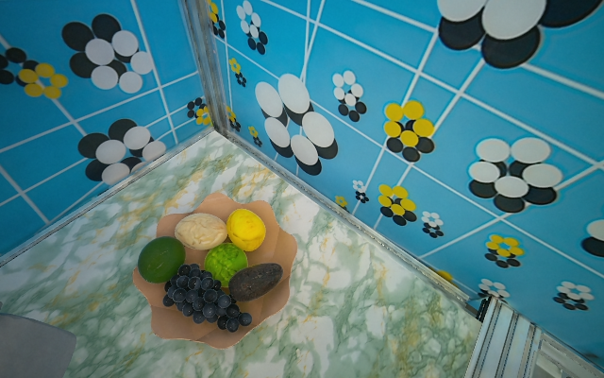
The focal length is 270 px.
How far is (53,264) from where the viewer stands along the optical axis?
1.531 ft

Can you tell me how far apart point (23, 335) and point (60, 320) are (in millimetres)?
312

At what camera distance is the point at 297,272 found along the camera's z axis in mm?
494

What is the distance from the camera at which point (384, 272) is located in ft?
1.67

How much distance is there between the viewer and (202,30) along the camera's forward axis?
1.738 feet

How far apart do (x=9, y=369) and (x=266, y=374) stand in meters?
0.31

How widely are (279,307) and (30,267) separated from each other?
0.44 m

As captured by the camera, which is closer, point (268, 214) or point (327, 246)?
point (268, 214)

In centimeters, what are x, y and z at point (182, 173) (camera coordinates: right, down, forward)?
(-26.7, -3.5, 59.7)

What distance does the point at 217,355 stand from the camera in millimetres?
412

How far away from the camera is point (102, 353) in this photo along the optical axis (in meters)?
0.40

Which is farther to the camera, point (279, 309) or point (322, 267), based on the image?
point (322, 267)

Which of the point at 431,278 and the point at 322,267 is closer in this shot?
the point at 322,267

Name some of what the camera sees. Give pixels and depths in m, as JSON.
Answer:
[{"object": "dark avocado", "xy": [247, 285], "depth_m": 0.390}, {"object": "dark grapes", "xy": [202, 305], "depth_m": 0.385}, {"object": "yellow lemon", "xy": [248, 229], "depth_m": 0.437}, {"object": "beige fruit", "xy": [200, 226], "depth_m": 0.429}, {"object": "deep green fruit", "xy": [159, 270], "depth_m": 0.391}]

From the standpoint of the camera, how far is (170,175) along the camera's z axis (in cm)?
59.2

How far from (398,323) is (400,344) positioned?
1.22 inches

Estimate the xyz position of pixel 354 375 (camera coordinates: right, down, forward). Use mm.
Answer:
(81, 287, 412)

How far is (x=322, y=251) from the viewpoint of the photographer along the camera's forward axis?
521 millimetres
